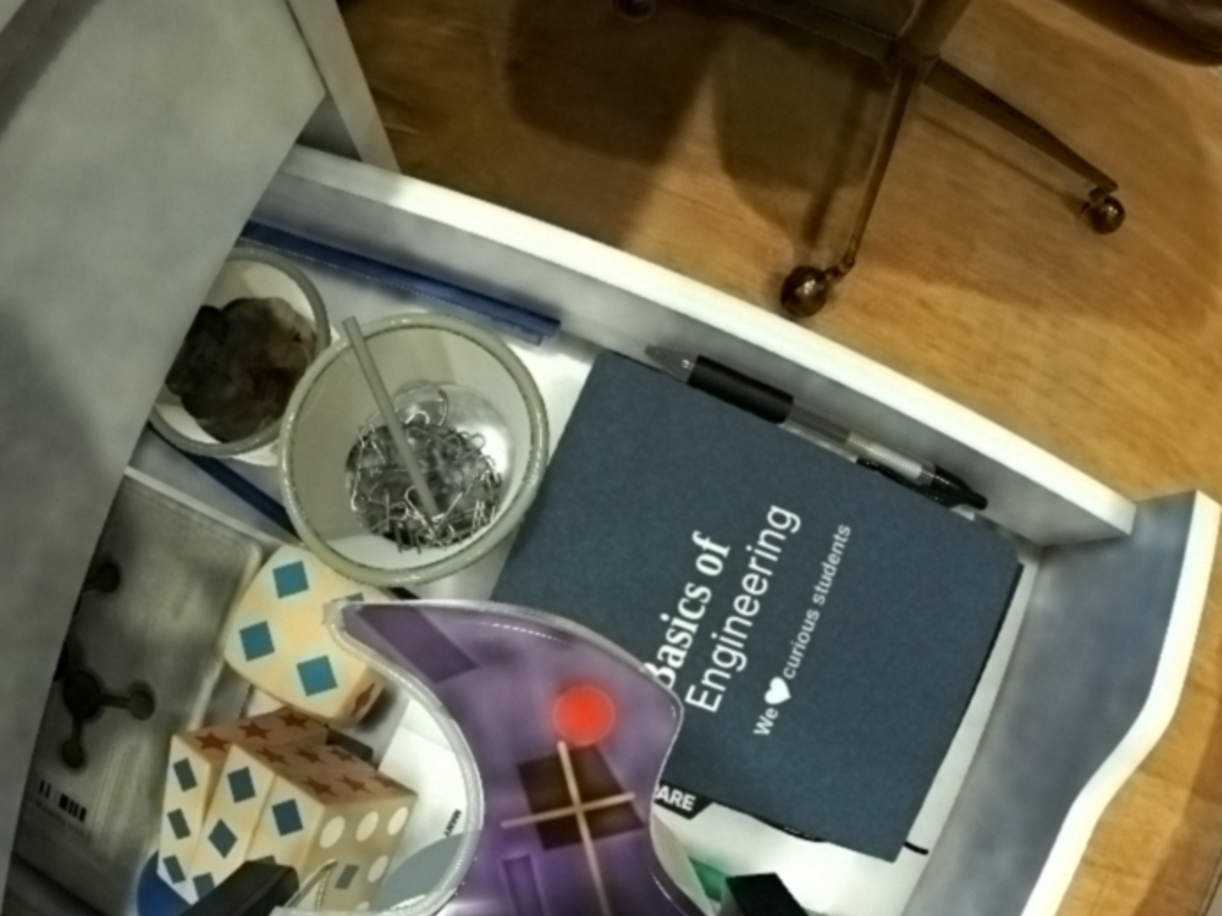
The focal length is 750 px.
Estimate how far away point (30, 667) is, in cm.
16.8
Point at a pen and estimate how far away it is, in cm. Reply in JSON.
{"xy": [679, 361], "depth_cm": 25.2}
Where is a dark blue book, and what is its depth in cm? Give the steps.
Position in the image: (841, 735)
Opposite edges: (680, 789), (830, 450)
Apparent span = √((830 − 680)² + (789 − 450)²) = 371 px
Actual span ≈ 12.9 cm
Distance = focal length × actual span ÷ apparent span = 750 × 12.9 ÷ 371 = 26.1 cm
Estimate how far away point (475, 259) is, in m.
0.251
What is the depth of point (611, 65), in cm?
85.2
